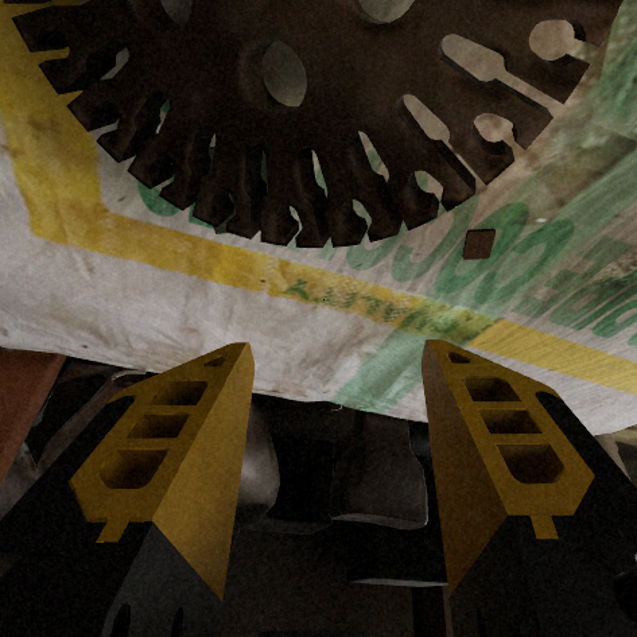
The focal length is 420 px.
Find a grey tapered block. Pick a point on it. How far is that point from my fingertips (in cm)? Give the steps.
Where the fingertips would meet: pixel (339, 355), depth ≈ 13.2 cm
Grey tapered block: pixel (387, 472), depth ≈ 45.5 cm
Ahead = object depth - fingertip depth = 45.5 - 13.2 = 32.3 cm
Right of the fingertips ≈ 4.5 cm
Down from the fingertips ≈ 18.6 cm
Straight-line distance = √(ahead² + right² + down²) = √(32.3² + 4.5² + 18.6²) = 37.5 cm
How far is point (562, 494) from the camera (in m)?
0.07
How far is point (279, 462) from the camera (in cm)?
73.1
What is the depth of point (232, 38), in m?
0.12
